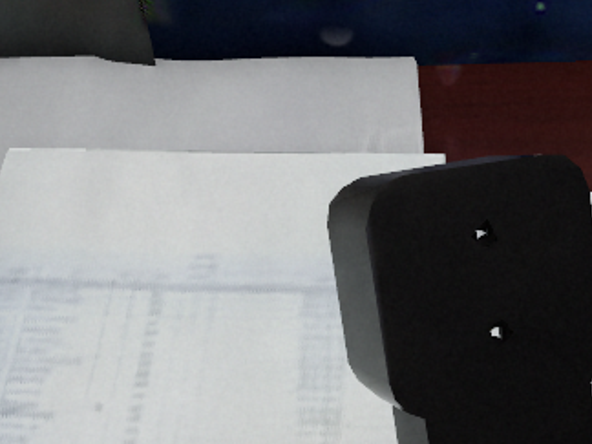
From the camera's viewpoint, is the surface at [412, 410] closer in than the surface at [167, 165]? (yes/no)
yes
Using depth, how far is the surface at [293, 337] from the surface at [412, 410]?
The straight-line distance between the surface at [293, 337] and the surface at [412, 410] is 0.230 metres.
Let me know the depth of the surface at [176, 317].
Along the camera's viewing axis, the surface at [176, 317] is 0.451 metres out.
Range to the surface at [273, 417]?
The camera is separated from the surface at [273, 417] by 0.418 metres.
